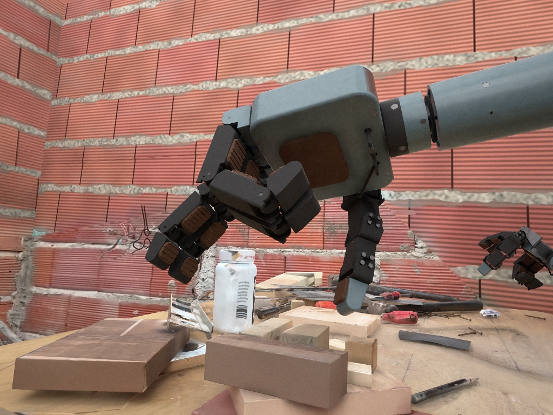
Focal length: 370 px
Measured from the camera, the white glue bottle located at (234,282) is 631 millimeters away.
The camera is separated from the black pencil located at (470,381) by 424 millimeters.
Behind the brown wood bar located at (264,376), at a greater camera distance, sits the metal channel bar located at (200,314), by 343 millimeters.
Between the dark brown plank located at (61,361) and point (491,60), the nearer to the camera turns out to be the dark brown plank located at (61,361).
The camera depth at point (472,379) is 428 millimeters.
